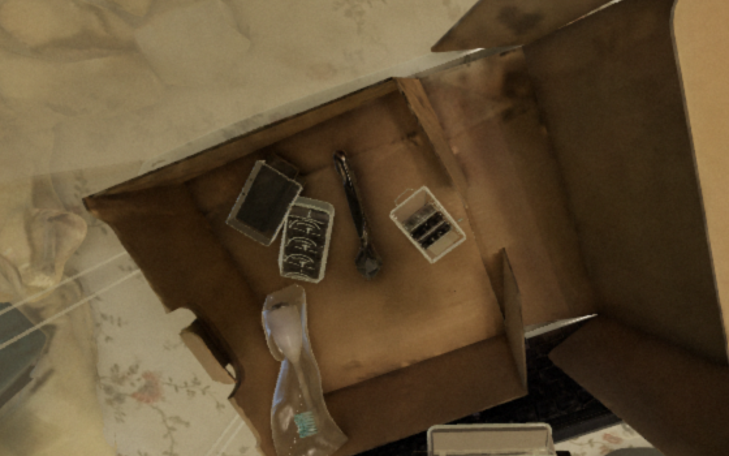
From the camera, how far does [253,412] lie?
15.29 inches

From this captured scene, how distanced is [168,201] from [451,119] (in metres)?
0.261

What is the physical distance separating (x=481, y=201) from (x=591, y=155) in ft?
0.381

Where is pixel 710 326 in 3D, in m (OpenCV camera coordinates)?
(0.254, 0.073, 0.231)

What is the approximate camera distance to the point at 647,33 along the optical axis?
0.192 meters

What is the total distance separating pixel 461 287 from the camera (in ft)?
1.326

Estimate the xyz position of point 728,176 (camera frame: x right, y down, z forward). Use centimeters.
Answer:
(12.2, -1.7, 10.5)

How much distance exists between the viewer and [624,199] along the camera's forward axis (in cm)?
26.2

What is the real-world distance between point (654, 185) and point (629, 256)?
7.8cm

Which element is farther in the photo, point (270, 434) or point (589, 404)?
point (270, 434)

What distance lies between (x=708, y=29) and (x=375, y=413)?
0.406m

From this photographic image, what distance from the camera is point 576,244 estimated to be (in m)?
0.345

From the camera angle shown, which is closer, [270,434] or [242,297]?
[270,434]

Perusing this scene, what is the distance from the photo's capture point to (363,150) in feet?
1.257

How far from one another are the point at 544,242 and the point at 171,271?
0.329 metres

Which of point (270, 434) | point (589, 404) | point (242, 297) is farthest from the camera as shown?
point (242, 297)

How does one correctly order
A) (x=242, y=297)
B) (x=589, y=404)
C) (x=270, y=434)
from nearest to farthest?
(x=589, y=404)
(x=270, y=434)
(x=242, y=297)

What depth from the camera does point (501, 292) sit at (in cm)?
39.7

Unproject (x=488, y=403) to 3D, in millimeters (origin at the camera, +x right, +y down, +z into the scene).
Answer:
(116, 160, 334)

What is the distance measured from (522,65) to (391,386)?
0.347 m

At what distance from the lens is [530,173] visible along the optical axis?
340 mm

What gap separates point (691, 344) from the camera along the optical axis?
25.6cm
